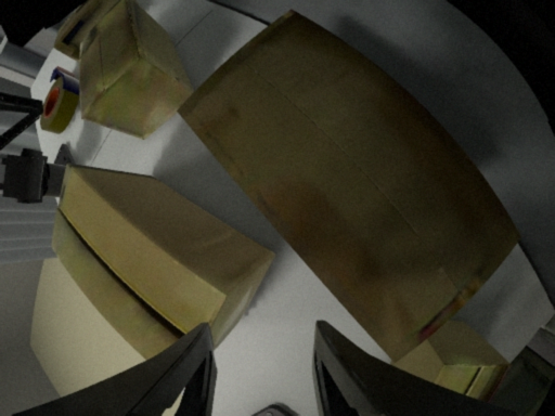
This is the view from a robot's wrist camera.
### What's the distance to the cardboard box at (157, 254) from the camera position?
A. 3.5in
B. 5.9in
B. 5.9in

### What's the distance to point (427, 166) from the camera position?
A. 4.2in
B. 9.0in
A. 4.2in

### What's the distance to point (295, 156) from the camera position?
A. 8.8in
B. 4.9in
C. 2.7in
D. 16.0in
B. 4.9in

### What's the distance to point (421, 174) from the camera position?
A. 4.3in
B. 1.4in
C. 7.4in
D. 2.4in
A. 4.3in

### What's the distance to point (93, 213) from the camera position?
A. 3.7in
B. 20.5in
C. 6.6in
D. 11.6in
C. 6.6in

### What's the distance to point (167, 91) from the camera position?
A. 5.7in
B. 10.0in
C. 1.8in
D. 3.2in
B. 10.0in

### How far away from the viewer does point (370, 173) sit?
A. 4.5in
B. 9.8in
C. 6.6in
A. 4.5in

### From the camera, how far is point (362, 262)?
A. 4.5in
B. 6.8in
A. 4.5in

